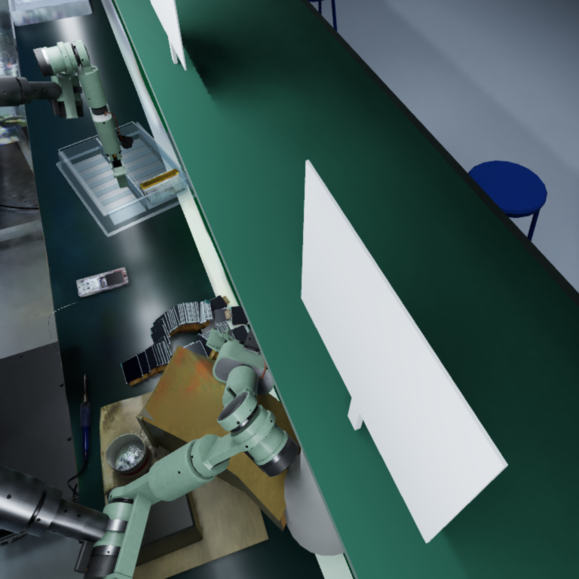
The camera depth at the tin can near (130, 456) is 106.7 centimetres.
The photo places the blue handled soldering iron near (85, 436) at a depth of 110.8 centimetres.
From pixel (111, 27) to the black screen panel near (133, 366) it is 173.6 centimetres.
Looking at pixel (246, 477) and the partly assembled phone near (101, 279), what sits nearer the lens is pixel (246, 477).
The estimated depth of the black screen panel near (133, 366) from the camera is 121.9 centimetres.
